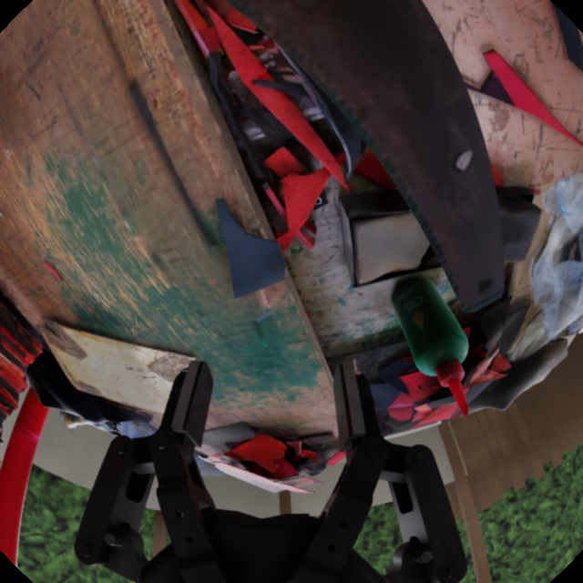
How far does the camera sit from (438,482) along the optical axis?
6.9 centimetres

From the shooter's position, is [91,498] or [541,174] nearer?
[91,498]

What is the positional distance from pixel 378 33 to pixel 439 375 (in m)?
0.232

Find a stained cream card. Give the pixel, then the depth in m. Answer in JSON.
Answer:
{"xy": [91, 369], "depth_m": 0.268}

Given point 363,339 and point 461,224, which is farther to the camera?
point 363,339

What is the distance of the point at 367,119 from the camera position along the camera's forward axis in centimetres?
8.0

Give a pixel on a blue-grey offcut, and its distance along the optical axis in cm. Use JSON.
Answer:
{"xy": [251, 267], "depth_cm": 17.2}

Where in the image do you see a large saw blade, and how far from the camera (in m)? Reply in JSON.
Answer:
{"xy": [365, 40], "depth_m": 0.063}

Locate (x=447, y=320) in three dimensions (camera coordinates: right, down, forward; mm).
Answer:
(136, 25, 206)

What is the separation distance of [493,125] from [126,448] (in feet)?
0.949

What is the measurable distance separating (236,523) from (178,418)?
4.7 cm

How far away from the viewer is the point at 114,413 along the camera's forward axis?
1.073ft

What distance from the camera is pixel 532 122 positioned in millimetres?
120

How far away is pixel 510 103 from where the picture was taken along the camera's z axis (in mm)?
112

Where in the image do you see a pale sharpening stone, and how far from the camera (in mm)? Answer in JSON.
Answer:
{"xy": [395, 250], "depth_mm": 193}

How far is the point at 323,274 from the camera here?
0.247m

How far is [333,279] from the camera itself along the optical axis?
0.252m

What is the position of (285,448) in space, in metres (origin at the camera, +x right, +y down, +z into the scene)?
(-0.009, 0.236, 0.356)

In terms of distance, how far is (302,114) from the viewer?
14.4cm

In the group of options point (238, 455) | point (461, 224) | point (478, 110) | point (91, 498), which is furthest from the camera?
point (238, 455)

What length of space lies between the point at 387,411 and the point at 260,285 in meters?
0.384
